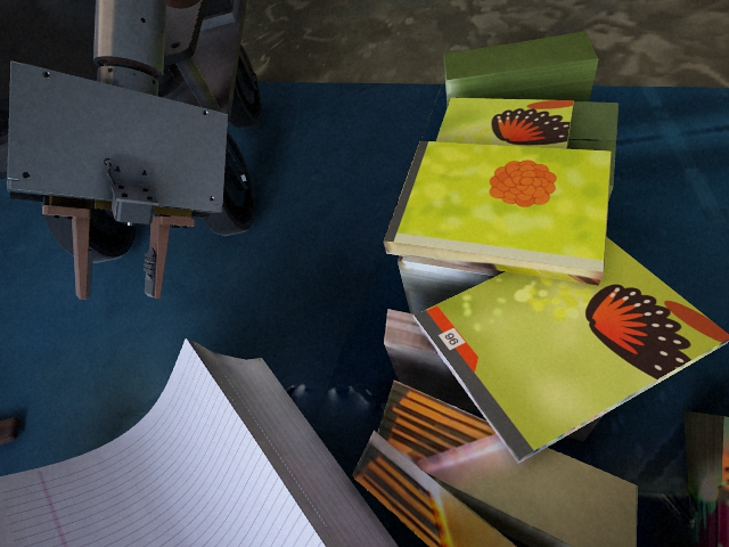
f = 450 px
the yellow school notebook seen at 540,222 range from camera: 48.5 cm
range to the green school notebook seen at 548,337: 44.0 cm
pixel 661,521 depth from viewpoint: 48.5 cm
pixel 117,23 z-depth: 32.6 cm
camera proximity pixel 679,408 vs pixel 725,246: pixel 679,408
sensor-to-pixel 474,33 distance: 107.0 cm
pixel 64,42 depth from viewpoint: 58.0 cm
